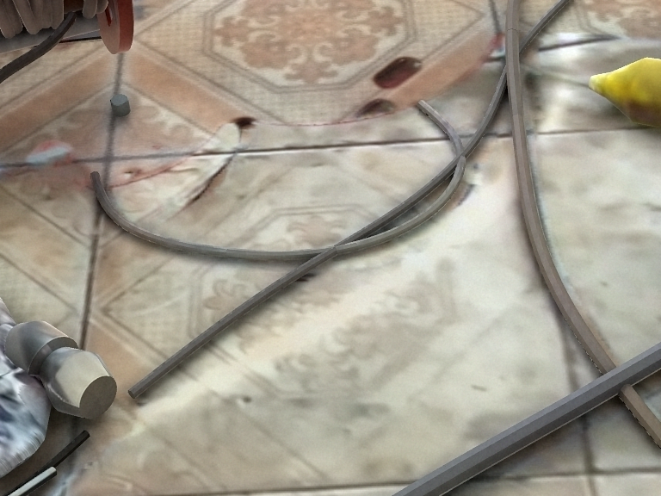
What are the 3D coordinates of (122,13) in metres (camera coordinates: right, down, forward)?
(-0.140, -0.158, 0.897)

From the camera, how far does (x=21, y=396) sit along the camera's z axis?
78.7cm

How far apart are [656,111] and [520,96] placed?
0.326ft

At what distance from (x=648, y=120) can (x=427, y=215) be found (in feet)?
0.604

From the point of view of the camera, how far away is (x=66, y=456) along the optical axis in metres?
0.782

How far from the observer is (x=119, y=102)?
1005 millimetres

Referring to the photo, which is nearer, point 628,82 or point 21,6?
point 21,6

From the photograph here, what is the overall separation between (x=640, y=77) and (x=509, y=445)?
0.325 m

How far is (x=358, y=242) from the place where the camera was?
891mm

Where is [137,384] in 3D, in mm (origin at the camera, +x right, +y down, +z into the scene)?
(-118, 83, 813)

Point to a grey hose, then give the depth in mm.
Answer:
(563, 416), 772 mm

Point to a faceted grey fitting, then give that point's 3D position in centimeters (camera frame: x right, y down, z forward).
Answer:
[46, 356], at (-17.0, 6.5, 79.9)

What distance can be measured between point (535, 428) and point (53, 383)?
0.925ft

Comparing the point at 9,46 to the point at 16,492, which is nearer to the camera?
the point at 16,492

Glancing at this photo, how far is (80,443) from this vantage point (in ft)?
2.584

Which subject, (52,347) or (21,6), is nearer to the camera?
(52,347)

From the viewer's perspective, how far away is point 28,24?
916mm

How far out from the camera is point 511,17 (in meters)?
1.049

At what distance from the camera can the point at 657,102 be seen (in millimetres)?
944
